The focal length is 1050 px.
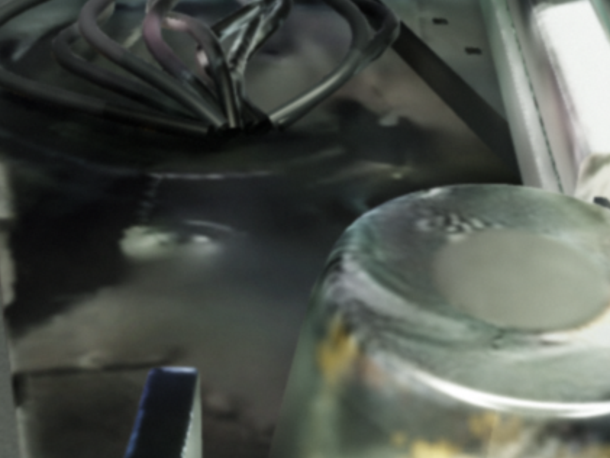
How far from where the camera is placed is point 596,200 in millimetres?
232

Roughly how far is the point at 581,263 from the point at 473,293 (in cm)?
1.9

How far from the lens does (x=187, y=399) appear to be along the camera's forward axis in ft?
0.46

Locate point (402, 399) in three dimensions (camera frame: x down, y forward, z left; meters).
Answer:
(0.022, 0.136, -0.013)

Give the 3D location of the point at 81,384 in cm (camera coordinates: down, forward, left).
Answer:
(3.2, 21.4, 4.5)

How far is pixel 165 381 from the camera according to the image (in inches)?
5.76

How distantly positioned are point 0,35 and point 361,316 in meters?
0.26

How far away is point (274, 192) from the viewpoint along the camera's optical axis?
28.0 cm

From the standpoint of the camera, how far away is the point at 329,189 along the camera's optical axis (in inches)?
11.13

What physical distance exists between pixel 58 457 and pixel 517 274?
0.10m

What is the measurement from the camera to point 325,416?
0.485ft

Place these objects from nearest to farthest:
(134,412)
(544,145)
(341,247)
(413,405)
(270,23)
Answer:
(413,405) < (341,247) < (134,412) < (544,145) < (270,23)

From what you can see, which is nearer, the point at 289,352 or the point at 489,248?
the point at 489,248

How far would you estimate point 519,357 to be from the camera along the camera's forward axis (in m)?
0.14

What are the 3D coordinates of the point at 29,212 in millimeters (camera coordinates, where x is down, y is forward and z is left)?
(-4, 267, 70)

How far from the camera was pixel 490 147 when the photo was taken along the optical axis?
30.5cm

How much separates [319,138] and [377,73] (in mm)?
51

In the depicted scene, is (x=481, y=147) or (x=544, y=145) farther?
(x=481, y=147)

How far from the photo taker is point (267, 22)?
34.1cm

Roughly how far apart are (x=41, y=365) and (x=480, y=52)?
0.598 feet

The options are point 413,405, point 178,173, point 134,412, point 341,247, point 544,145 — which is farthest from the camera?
point 178,173

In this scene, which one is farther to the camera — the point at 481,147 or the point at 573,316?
the point at 481,147

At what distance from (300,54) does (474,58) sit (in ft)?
0.20
